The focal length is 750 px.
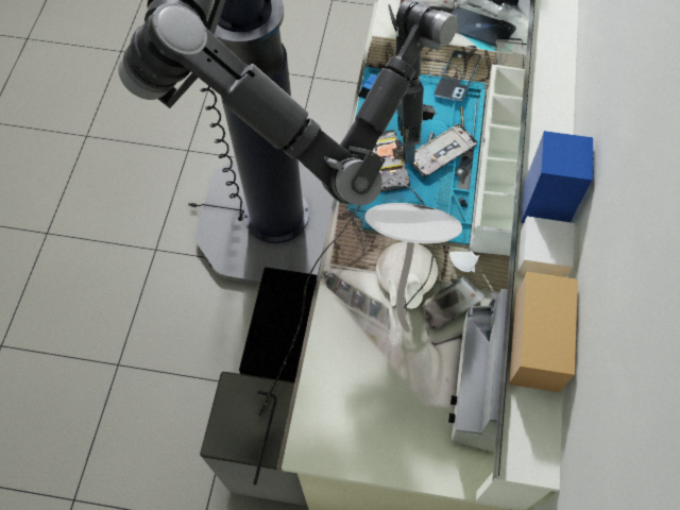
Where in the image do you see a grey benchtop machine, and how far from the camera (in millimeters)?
(475,369), 1399 millimeters

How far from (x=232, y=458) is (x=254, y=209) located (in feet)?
2.80

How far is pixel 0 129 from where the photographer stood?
8.875 feet

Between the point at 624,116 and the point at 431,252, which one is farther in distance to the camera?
the point at 431,252

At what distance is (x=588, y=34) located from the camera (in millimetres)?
1506

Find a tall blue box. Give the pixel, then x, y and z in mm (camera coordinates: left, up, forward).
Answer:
(557, 165), at (-369, 153, 1263)

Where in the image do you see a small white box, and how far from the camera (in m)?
(541, 239), 1.323 m

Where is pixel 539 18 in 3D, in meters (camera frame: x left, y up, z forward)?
(-0.441, 0.523, 1.646)

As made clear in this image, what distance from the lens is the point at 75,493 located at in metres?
2.12

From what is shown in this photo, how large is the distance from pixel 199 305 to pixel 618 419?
1648 millimetres

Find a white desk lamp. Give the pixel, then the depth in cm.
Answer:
(431,226), 138.7 cm

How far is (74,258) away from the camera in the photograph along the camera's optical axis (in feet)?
8.07

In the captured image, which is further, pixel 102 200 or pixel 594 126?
pixel 102 200

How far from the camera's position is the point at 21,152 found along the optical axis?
8.719 feet

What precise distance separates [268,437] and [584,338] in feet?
2.71

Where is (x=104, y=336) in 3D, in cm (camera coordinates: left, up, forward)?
(72.6, -25.1, 233.6)

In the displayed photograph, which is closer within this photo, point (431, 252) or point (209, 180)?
point (431, 252)

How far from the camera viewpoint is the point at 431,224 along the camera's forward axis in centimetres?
139.6

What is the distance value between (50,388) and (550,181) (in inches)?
65.33

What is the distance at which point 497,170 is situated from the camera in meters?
1.64

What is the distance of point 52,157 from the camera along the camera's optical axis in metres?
2.65
